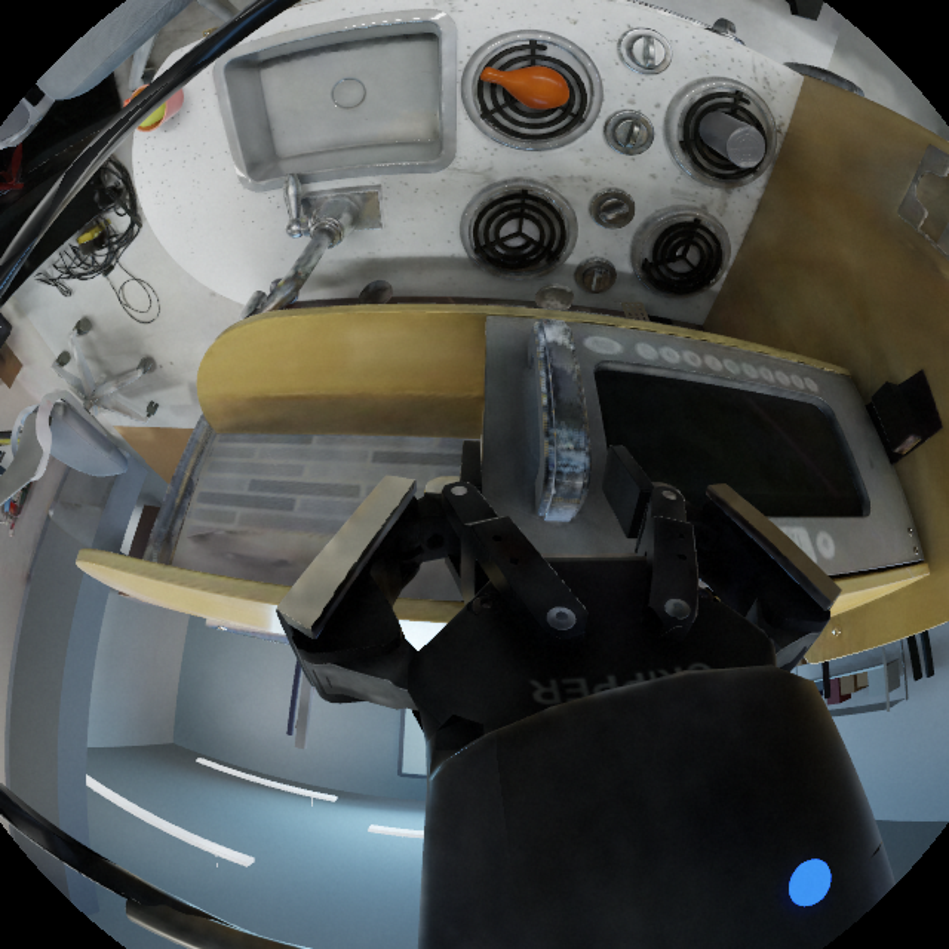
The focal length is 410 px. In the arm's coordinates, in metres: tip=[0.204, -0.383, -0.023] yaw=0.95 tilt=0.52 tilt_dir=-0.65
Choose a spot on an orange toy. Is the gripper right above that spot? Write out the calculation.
Orange toy: pixel (540, 94)
Where the gripper would land: (535, 355)
Offset right in the picture: about 0.013 m
Offset up in the picture: about 0.103 m
Picture right, in the arm's axes = (cos(yaw), sin(yaw)) = (cos(0.95), sin(0.95)) = (0.582, 0.813)
Picture up, in the arm's axes = (-sin(yaw), cos(yaw)) = (-0.813, 0.582)
Move = offset right * picture right + offset up * picture up = 0.013 * (0.582, 0.813) + 0.103 * (-0.813, 0.582) = (-0.076, 0.071) m
New position = tip + move = (0.204, -0.383) + (-0.076, 0.071) = (0.128, -0.312) m
Length of the move = sqrt((-0.076)^2 + 0.071^2) = 0.104 m
Lined up (within 0.02 m)? 0.104 >= 0.02, so no
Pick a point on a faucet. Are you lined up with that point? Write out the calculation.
Faucet: pixel (286, 291)
Where the gripper would land: (535, 355)
Offset right in the picture: about -0.191 m
Offset up in the picture: about -0.034 m (measured parallel to the ground, though from here the point appears above the landing spot)
Picture right, in the arm's axes = (cos(yaw), sin(yaw)) = (cos(0.95), sin(0.95)) = (0.582, 0.813)
Picture up, in the arm's axes = (-sin(yaw), cos(yaw)) = (-0.813, 0.582)
Move = offset right * picture right + offset up * picture up = -0.191 * (0.582, 0.813) + (-0.034) * (-0.813, 0.582) = (-0.084, -0.175) m
New position = tip + move = (0.204, -0.383) + (-0.084, -0.175) = (0.120, -0.558) m
Length of the move = sqrt((-0.084)^2 + (-0.175)^2) = 0.194 m
Lined up (within 0.02 m)? 0.194 >= 0.02, so no
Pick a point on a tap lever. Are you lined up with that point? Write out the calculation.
Tap lever: pixel (294, 202)
Where the gripper would land: (535, 355)
Offset right in the picture: about -0.231 m
Offset up in the picture: about -0.005 m (measured parallel to the ground, though from here the point appears above the landing spot)
Picture right, in the arm's axes = (cos(yaw), sin(yaw)) = (cos(0.95), sin(0.95)) = (0.582, 0.813)
Picture up, in the arm's axes = (-sin(yaw), cos(yaw)) = (-0.813, 0.582)
Move = offset right * picture right + offset up * picture up = -0.231 * (0.582, 0.813) + (-0.005) * (-0.813, 0.582) = (-0.130, -0.191) m
New position = tip + move = (0.204, -0.383) + (-0.130, -0.191) = (0.074, -0.574) m
Length of the move = sqrt((-0.130)^2 + (-0.191)^2) = 0.231 m
Lined up (within 0.02 m)? 0.231 >= 0.02, so no
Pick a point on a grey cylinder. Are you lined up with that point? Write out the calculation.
Grey cylinder: pixel (748, 141)
Where the gripper would land: (535, 355)
Offset right in the picture: about 0.198 m
Offset up in the picture: about 0.111 m
Picture right, in the arm's axes = (cos(yaw), sin(yaw)) = (cos(0.95), sin(0.95)) = (0.582, 0.813)
Picture up, in the arm's axes = (-sin(yaw), cos(yaw)) = (-0.813, 0.582)
Move = offset right * picture right + offset up * picture up = 0.198 * (0.582, 0.813) + 0.111 * (-0.813, 0.582) = (0.025, 0.226) m
New position = tip + move = (0.204, -0.383) + (0.025, 0.226) = (0.229, -0.157) m
Length of the move = sqrt(0.025^2 + 0.226^2) = 0.227 m
Lined up (within 0.02 m)? 0.227 >= 0.02, so no
